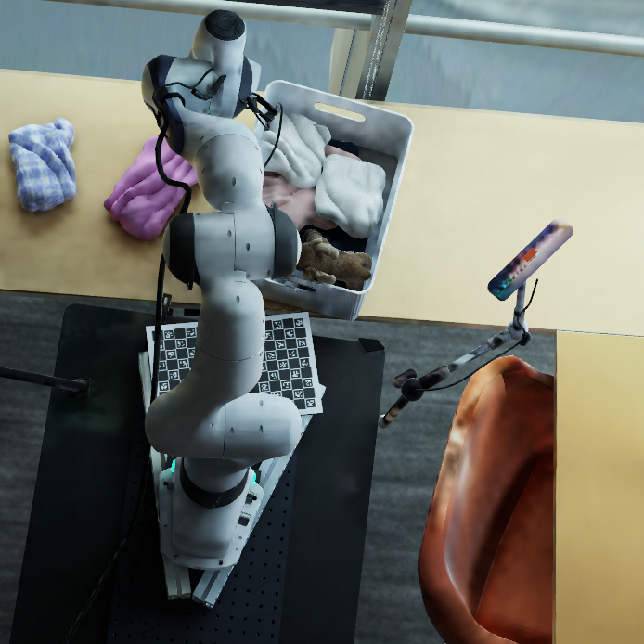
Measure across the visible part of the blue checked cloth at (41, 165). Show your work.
Real size ≈ 11.0 cm
Endpoints: (14, 170), (73, 160)
Size in the image = sqrt((73 - 14)^2 + (170 - 160)^2) = 60 px
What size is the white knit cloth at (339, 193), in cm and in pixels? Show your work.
Real size ≈ 13.4 cm
Endpoints: (316, 187), (383, 205)
Size in the image = sqrt((383 - 316)^2 + (205 - 187)^2) = 69 px
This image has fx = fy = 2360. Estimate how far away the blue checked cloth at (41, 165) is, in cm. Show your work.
Depth = focal length * real size / size in the image = 2360 * 11.0 / 60 = 432.7 cm
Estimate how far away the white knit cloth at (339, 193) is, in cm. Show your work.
Depth = focal length * real size / size in the image = 2360 * 13.4 / 69 = 458.3 cm
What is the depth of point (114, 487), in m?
4.257
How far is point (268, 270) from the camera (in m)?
3.754
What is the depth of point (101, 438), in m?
4.286
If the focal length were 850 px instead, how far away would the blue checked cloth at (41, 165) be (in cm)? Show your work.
Depth = focal length * real size / size in the image = 850 * 11.0 / 60 = 155.8 cm
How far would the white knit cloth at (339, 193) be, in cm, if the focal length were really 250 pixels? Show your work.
Depth = focal length * real size / size in the image = 250 * 13.4 / 69 = 48.6 cm
